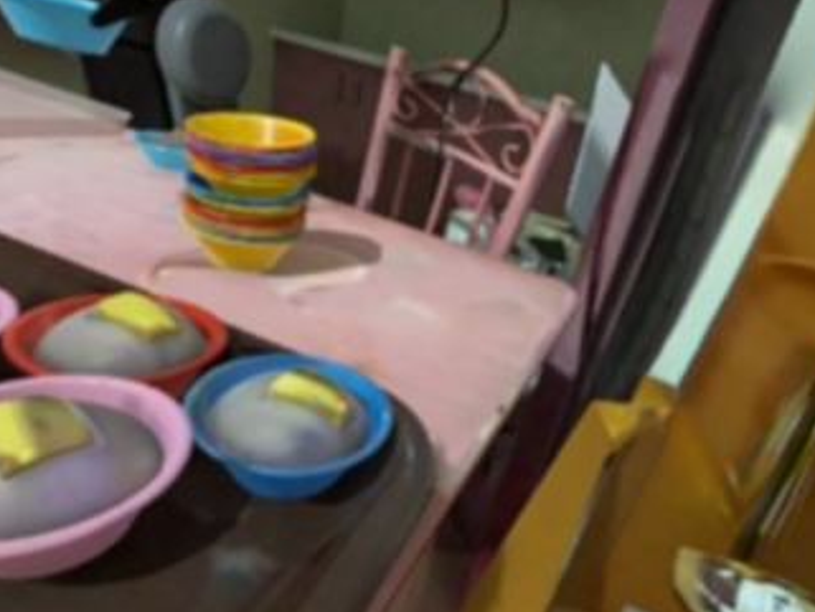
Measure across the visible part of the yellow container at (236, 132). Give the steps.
Physical span ≈ 7.5 cm
Edge pixels: (193, 132), (314, 132)
Span in the image = 314 - 193 = 121 px
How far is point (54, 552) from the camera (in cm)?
14.4
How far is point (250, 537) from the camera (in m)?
0.182
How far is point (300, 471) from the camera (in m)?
0.175
